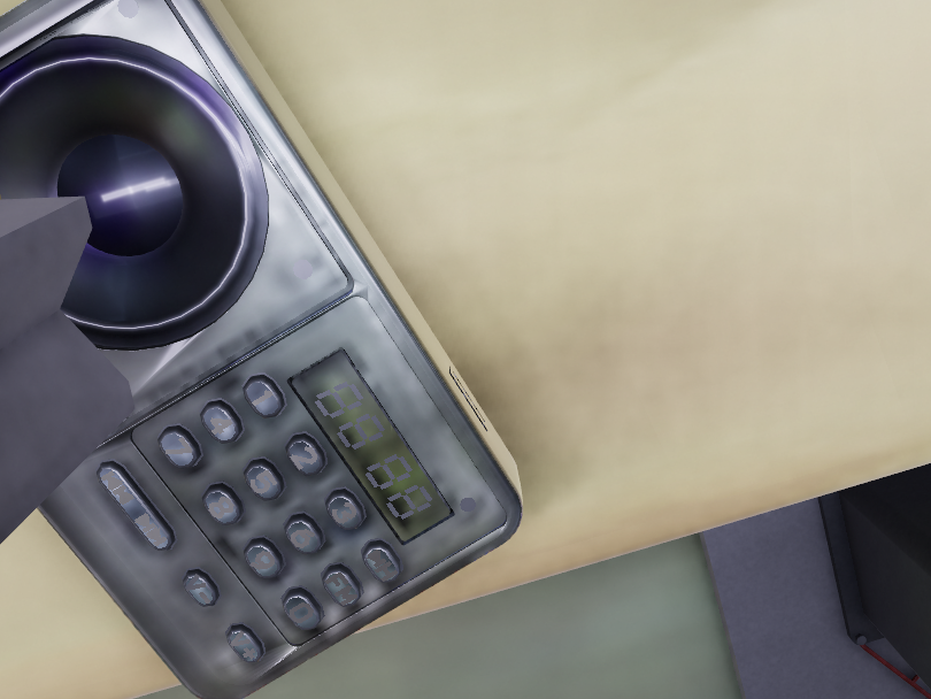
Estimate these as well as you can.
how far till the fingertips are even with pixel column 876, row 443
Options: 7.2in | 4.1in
4.1in
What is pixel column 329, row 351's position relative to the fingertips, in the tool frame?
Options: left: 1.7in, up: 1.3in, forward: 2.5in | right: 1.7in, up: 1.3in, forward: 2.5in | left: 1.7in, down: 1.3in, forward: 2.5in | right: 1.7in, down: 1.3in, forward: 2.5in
left: 1.7in, down: 1.3in, forward: 2.5in
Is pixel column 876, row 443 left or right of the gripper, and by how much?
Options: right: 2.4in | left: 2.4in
right: 2.4in
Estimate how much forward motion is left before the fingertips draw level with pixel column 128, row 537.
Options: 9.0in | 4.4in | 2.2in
2.2in
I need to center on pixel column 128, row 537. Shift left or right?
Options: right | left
left
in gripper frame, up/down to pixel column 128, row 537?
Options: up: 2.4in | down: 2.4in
down: 2.4in
